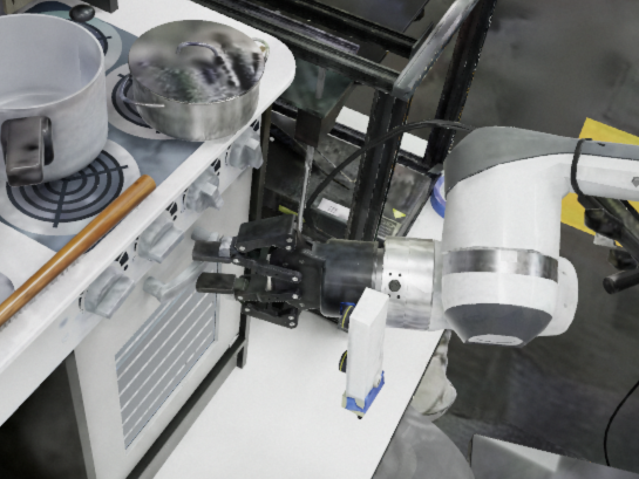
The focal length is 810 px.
- the grey pot at (22, 122) z distance from camera: 60.2 centimeters
- d(the grey pot at (22, 122), the steel pot lid at (157, 56)): 15.2 centimeters
- distance between the hob knob at (104, 289) and the spot at pixel (630, 321): 213.0 centimeters
- closest to lens, the spot at pixel (474, 357) or the hob knob at (104, 289): the hob knob at (104, 289)
- the steel pot lid at (157, 56)/the spot at pixel (8, 425) farther from lens: the spot at pixel (8, 425)
- shallower of the spot at pixel (346, 87) and the spot at pixel (630, 321): the spot at pixel (346, 87)
- 3D distance between the spot at pixel (262, 182) and the spot at pixel (474, 357): 154.8 centimeters
- Euclidean the spot at pixel (346, 87)–the spot at pixel (93, 192): 43.0 centimeters
